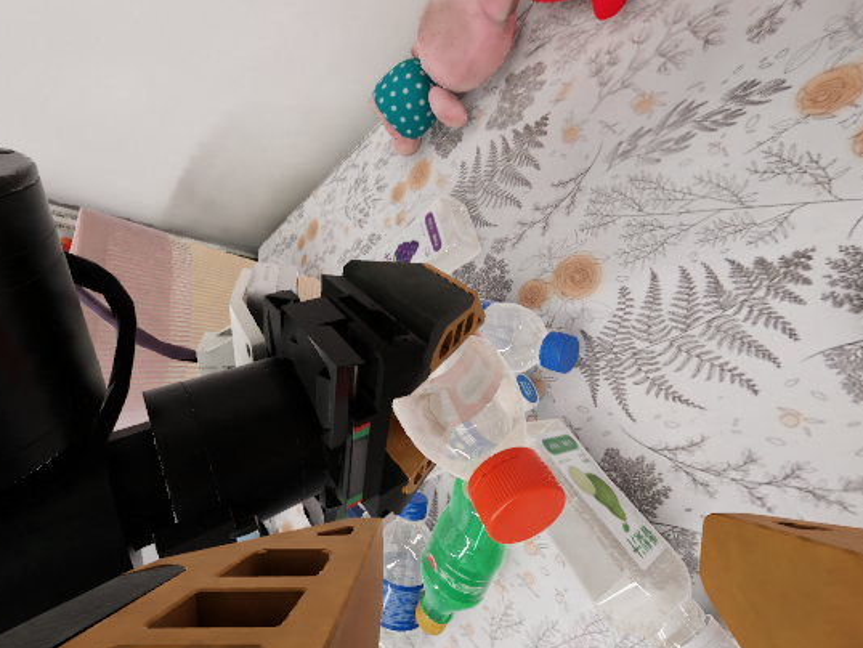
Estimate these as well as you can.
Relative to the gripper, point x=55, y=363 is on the left.
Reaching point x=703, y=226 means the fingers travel 17.5 cm to the right, 8.7 cm up and 20.3 cm forward.
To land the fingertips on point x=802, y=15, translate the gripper 22.0 cm to the right, 21.4 cm up and 19.2 cm forward.
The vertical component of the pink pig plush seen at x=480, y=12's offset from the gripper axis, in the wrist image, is 29.3 cm up.
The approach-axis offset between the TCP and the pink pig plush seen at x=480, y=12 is 31.1 cm.
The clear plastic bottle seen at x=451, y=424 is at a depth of 15.0 cm.
